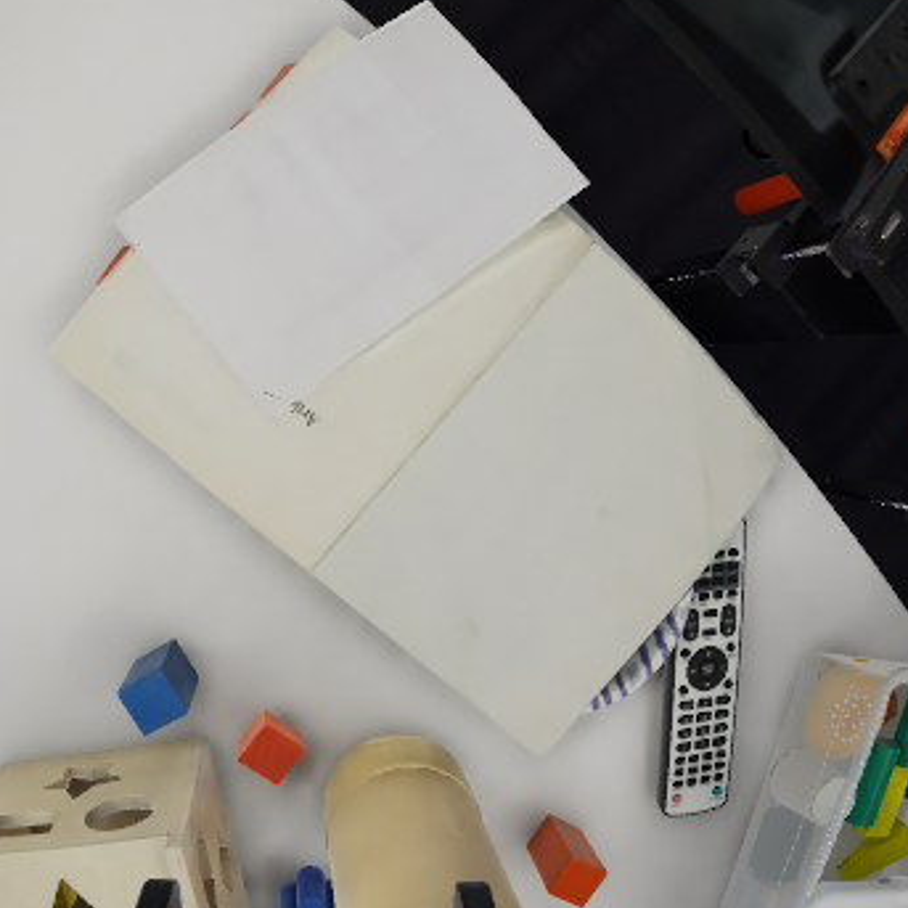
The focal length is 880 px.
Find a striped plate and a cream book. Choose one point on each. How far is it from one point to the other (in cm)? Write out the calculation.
Striped plate: pixel (634, 671), depth ≈ 50.0 cm
Cream book: pixel (528, 530), depth ≈ 47.1 cm
Difference across the image ≈ 11.2 cm
Depth difference = 50.0 − 47.1 = 2.9 cm
Straight-line distance = √(difference across the image² + depth difference²) = √(11.2² + 2.9²) = 11.6 cm
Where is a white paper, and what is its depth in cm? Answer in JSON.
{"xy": [332, 154], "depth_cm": 43.3}
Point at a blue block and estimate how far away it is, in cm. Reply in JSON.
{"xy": [146, 681], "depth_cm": 45.9}
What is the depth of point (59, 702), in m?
0.521
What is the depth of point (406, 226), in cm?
44.1
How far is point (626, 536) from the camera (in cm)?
47.7
